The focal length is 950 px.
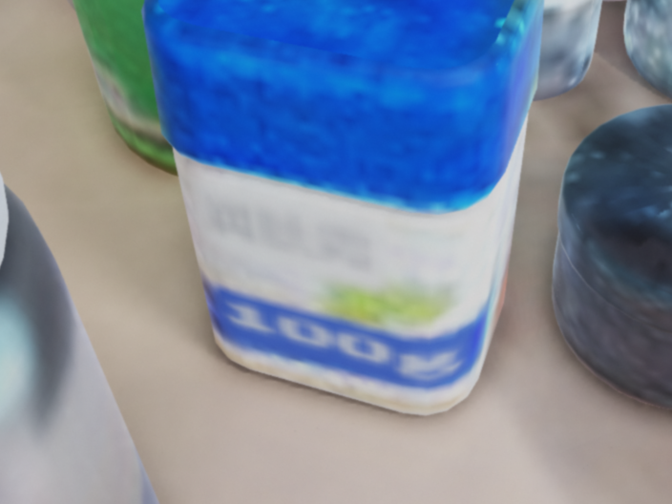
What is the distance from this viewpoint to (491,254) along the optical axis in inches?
6.73

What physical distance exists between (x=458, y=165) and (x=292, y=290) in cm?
4.9

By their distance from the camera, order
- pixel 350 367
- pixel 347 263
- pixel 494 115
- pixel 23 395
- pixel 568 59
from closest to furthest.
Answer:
pixel 23 395, pixel 494 115, pixel 347 263, pixel 350 367, pixel 568 59

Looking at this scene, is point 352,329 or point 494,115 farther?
point 352,329

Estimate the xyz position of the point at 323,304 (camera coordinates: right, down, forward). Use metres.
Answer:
(-0.002, 0.010, 0.179)

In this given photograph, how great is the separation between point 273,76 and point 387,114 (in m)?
0.018

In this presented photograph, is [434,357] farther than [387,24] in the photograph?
Yes

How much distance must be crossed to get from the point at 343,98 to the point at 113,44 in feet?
0.345

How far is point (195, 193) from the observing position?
0.561 feet

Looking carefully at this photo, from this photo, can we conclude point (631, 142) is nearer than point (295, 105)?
No

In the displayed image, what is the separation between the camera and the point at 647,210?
7.02 inches

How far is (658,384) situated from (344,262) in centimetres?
6.9

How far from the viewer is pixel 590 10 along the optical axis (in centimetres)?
24.9

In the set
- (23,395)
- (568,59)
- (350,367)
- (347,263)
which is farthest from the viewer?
(568,59)

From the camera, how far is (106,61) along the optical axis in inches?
9.27

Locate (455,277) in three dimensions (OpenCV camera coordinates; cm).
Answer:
(2.1, 0.4, 16.5)

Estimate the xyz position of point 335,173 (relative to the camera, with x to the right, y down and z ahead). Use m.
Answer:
(0.000, -0.013, 0.152)

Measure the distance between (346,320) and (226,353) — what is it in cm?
3.7

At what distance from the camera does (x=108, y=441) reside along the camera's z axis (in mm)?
134

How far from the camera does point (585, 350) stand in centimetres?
19.5

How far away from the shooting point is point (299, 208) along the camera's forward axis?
162mm

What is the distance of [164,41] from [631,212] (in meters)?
0.092

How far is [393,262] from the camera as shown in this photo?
0.163 meters
